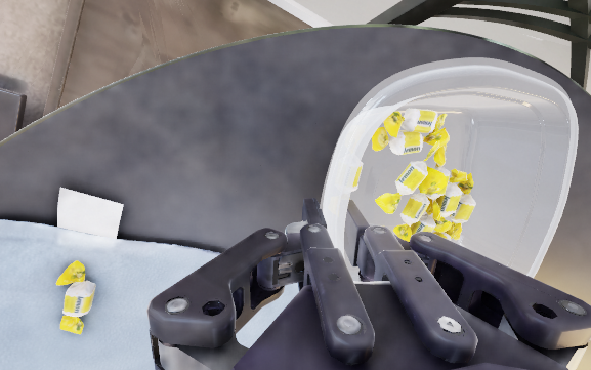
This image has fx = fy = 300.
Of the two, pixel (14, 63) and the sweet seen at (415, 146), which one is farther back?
pixel (14, 63)
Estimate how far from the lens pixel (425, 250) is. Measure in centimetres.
about 12.0 centimetres
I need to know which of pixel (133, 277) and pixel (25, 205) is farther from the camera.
pixel (133, 277)
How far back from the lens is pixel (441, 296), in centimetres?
about 8.5 centimetres
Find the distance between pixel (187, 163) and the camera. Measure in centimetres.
about 21.5 centimetres
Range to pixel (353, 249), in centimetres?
about 14.3 centimetres
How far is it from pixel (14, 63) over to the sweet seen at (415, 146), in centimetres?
about 98.1 centimetres
